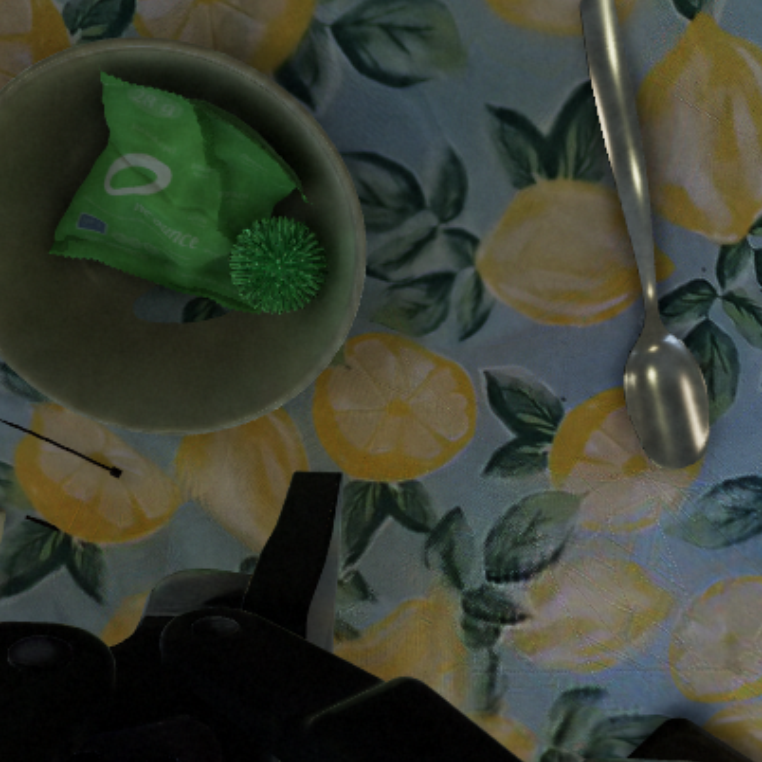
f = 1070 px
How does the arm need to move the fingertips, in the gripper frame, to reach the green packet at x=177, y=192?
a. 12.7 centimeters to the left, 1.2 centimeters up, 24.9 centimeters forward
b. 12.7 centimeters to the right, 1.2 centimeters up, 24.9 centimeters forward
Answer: a
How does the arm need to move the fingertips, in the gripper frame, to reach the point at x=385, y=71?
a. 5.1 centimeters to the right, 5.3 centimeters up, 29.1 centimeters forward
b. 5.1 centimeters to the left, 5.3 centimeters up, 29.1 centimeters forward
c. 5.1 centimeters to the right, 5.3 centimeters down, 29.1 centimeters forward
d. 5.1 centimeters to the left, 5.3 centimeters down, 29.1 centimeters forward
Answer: b
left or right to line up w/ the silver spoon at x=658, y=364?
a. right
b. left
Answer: a
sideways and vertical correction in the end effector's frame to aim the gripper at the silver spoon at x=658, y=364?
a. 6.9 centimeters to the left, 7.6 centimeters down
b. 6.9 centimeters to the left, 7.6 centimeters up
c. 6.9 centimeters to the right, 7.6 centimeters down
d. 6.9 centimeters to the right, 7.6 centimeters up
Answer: c
